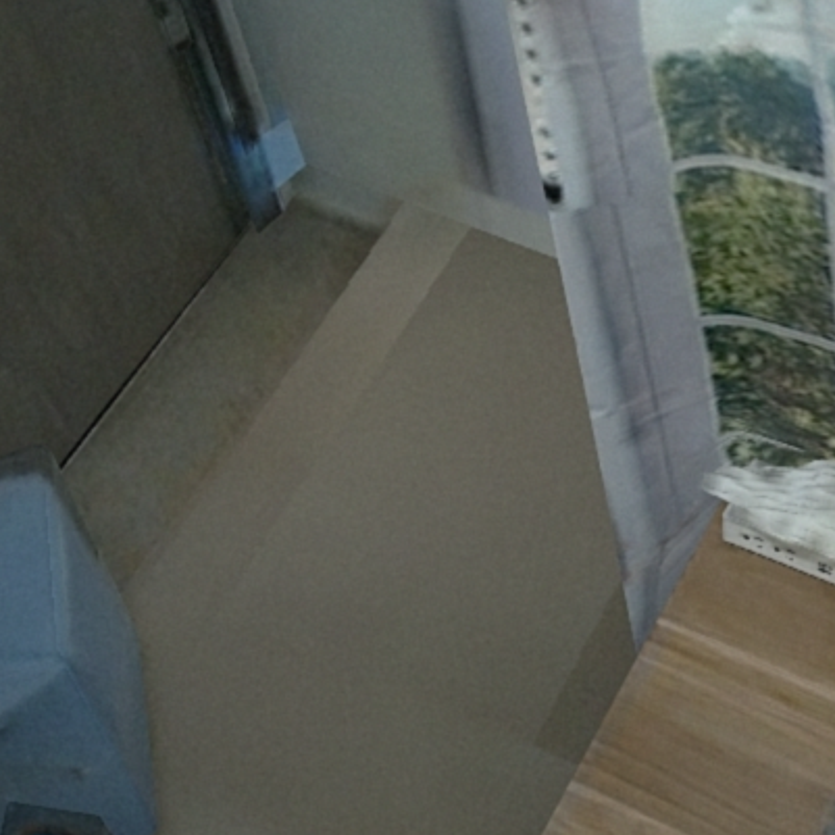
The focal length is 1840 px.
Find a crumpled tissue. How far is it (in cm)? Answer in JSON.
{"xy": [821, 492], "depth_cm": 161.6}
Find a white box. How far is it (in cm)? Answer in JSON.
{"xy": [811, 563], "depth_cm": 163.2}
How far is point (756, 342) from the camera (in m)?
1.506
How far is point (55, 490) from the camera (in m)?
2.282
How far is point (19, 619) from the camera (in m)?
2.161
